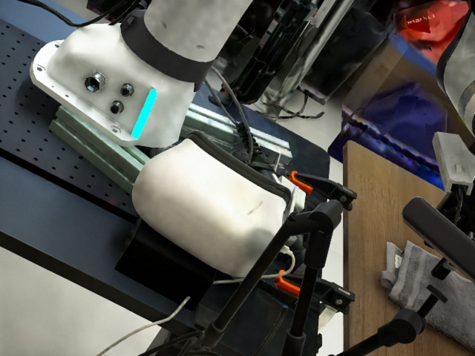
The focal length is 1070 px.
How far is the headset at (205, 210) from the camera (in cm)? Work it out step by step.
Actual size ~ 12.7 cm
Opposite edges: (183, 249), (235, 158)
Apparent size = sqrt((235 - 183)**2 + (249 - 158)**2) = 105 px
Distance = focal length * actual size / apparent size = 1070 * 12.7 / 105 = 129.4 cm
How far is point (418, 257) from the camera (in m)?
1.676
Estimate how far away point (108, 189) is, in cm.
139.2
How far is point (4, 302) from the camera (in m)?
2.209
